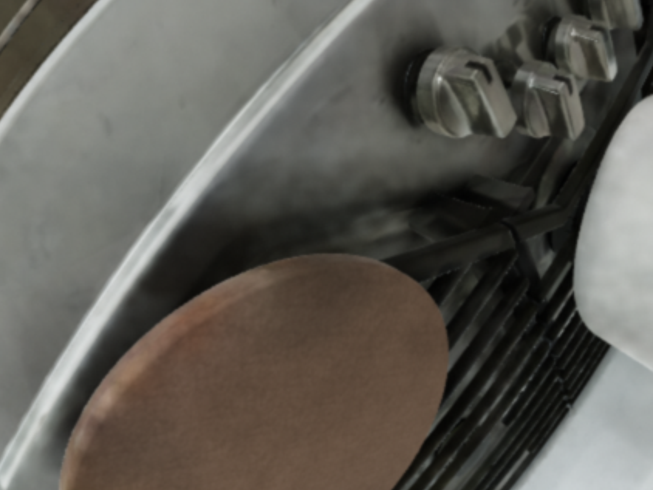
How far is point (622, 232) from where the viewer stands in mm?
239

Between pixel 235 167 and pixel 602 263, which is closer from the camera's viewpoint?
pixel 235 167

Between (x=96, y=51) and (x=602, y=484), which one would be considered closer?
(x=96, y=51)

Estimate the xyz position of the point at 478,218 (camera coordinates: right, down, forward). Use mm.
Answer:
(74, -14, 226)

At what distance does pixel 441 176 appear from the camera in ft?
0.825

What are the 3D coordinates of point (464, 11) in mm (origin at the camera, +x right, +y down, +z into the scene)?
(70, -121, 218)

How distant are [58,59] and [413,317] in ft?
0.523

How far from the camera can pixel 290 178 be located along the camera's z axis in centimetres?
19.4

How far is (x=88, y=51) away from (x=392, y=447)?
0.214 m

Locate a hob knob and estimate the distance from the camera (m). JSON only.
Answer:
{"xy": [596, 3], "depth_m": 0.261}

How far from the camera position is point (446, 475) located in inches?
12.72

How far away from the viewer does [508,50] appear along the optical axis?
0.249 meters

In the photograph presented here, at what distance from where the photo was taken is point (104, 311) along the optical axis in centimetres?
16.3

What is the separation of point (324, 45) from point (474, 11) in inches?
3.85

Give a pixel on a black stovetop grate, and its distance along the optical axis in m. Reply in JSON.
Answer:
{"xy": [444, 220], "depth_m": 0.237}

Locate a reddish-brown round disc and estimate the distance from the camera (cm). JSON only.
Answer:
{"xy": [215, 424], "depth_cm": 14.1}

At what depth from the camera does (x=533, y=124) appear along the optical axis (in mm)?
234

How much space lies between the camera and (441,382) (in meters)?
0.221

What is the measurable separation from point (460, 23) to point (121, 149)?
0.172m

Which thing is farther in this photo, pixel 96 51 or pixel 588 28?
pixel 588 28
